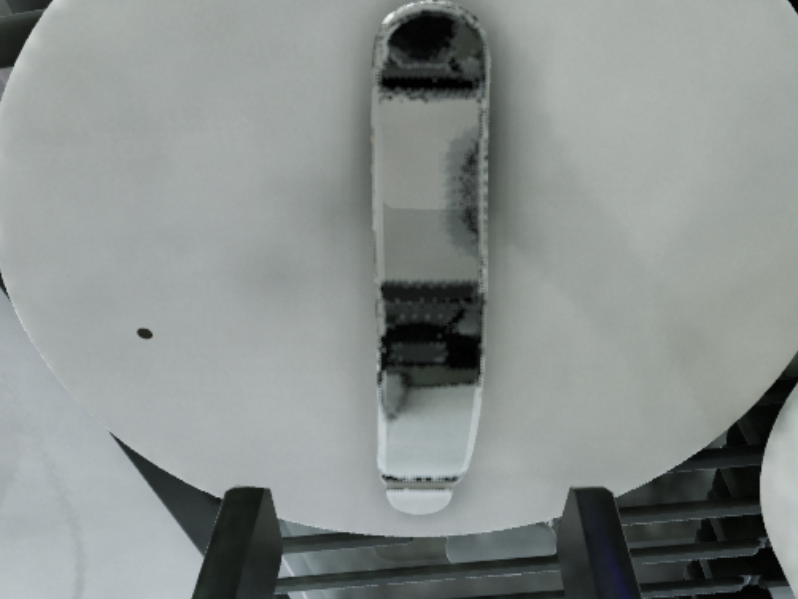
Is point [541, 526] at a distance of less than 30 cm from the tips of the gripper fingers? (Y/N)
Y

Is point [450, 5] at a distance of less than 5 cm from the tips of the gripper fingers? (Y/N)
N

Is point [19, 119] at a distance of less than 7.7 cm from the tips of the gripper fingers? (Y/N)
N

